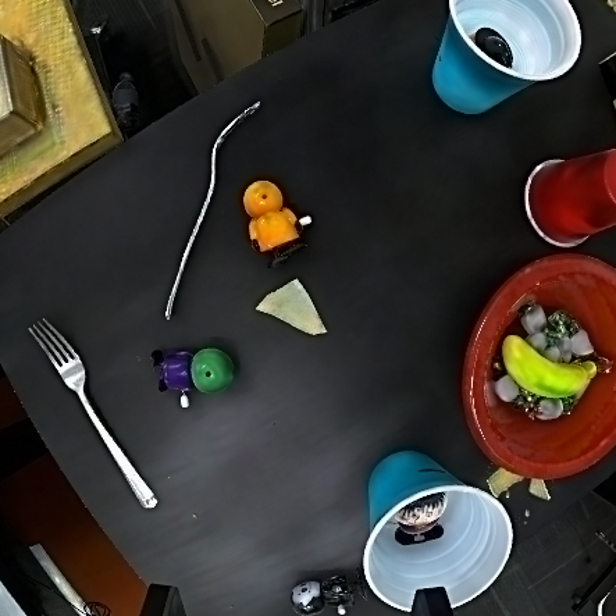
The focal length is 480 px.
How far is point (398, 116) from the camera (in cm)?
37.6
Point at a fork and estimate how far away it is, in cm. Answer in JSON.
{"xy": [75, 370], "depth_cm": 36.2}
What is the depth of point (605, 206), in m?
0.285
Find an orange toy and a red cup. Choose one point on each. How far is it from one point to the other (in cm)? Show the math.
Orange toy: at (267, 221), depth ~ 34.6 cm
Red cup: at (590, 206), depth ~ 30.0 cm
Difference across the image ~ 23.3 cm
Depth difference = 34.6 - 30.0 = 4.6 cm
Straight-line distance = sqrt(difference across the image**2 + depth difference**2) = sqrt(23.3**2 + 4.6**2) = 23.7 cm
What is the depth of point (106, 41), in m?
1.112
